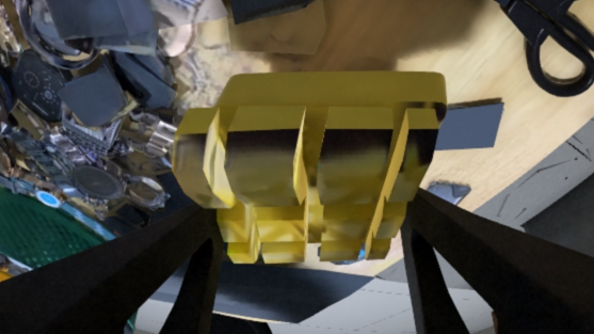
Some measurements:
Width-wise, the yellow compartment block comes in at 5.8 cm.
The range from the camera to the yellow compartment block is 7.4 cm.
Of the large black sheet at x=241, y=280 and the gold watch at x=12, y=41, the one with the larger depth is the large black sheet.
